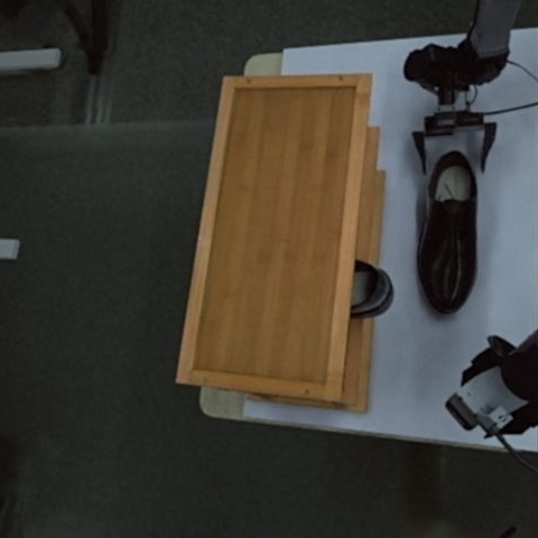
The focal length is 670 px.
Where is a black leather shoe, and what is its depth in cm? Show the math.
Location: (445, 260)
Edges: (446, 314), (448, 151)
Size in the image = sqrt((448 - 446)**2 + (314 - 151)**2) = 163 px
True size ~ 29.7 cm
Distance = focal length * true size / size in the image = 670 * 29.7 / 163 = 122.1 cm
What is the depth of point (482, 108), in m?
1.280
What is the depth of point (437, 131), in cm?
122.7
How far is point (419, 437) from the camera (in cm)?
115.1
